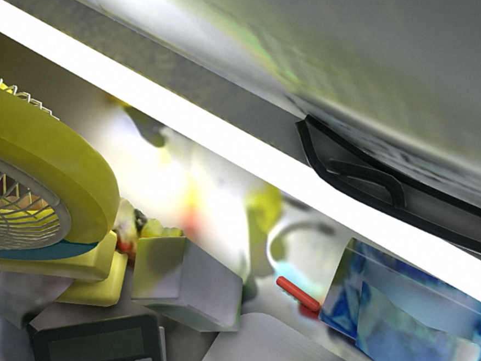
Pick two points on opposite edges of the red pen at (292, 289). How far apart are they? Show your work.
Actual size ≈ 4.9 cm
Endpoints: (277, 278), (318, 308)
Apparent size = √((318 − 277)² + (308 − 278)²) = 51 px
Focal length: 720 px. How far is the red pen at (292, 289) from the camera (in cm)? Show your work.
Distance from the camera = focal length × actual size / apparent size = 720 × 4.9 / 51 = 69.2 cm
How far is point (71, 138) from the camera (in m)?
0.458
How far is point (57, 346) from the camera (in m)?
0.636
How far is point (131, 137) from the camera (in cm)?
78.4
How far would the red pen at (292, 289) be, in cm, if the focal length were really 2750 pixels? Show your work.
Distance from the camera = focal length × actual size / apparent size = 2750 × 4.9 / 51 = 264.2 cm
